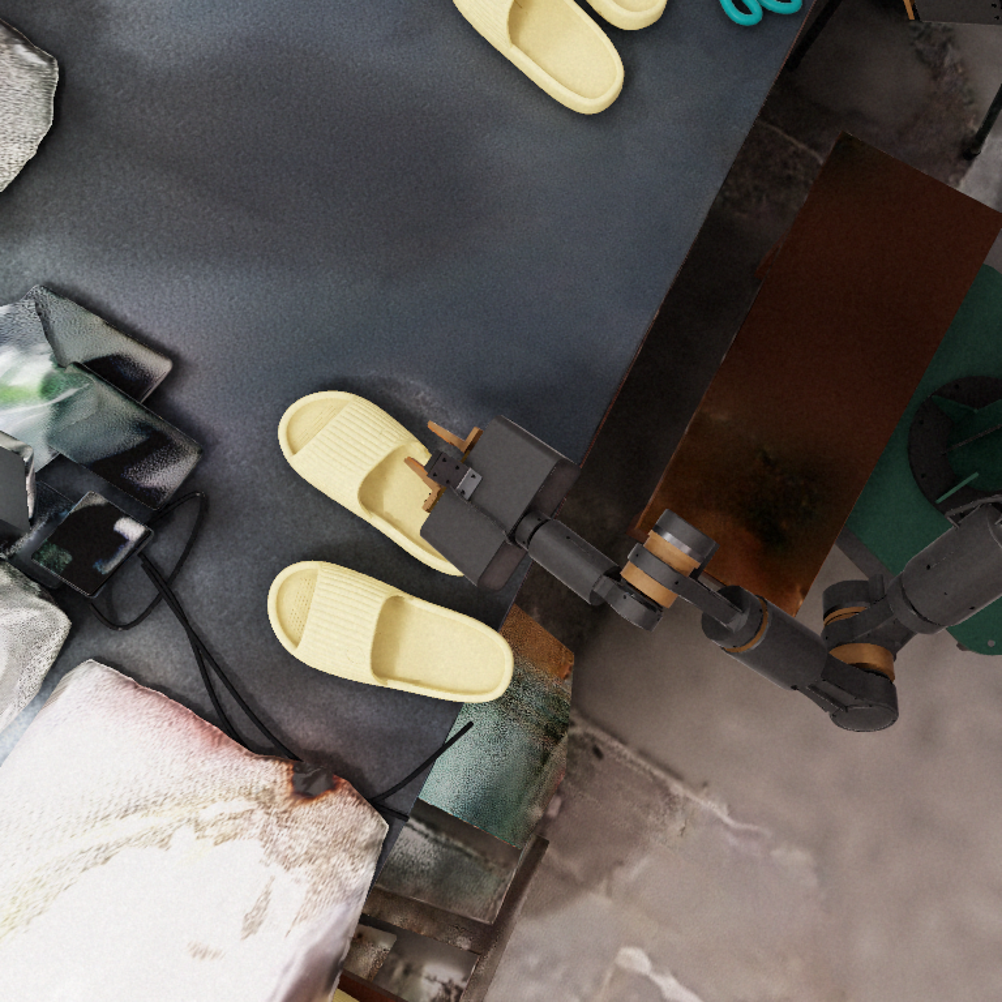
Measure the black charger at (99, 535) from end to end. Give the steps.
True size ≈ 8.8 cm
Endpoints: (61, 579), (123, 510)
Size in the image = √((123 - 61)² + (579 - 510)²) = 93 px
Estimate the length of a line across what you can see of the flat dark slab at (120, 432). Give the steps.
True size ≈ 8.5 cm
Endpoints: (93, 473), (140, 403)
Size in the image = √((140 - 93)² + (473 - 403)²) = 84 px
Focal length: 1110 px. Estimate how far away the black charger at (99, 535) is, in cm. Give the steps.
Distance = focal length × true size / size in the image = 1110 × 8.8 / 93 = 105.0 cm
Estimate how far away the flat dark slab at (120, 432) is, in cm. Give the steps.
Distance = focal length × true size / size in the image = 1110 × 8.5 / 84 = 112.3 cm
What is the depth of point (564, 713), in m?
1.851
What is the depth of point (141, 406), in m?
1.116
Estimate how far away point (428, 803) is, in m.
1.811
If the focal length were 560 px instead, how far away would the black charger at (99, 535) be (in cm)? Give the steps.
Distance = focal length × true size / size in the image = 560 × 8.8 / 93 = 53.0 cm
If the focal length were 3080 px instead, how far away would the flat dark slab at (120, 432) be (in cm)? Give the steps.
Distance = focal length × true size / size in the image = 3080 × 8.5 / 84 = 311.7 cm
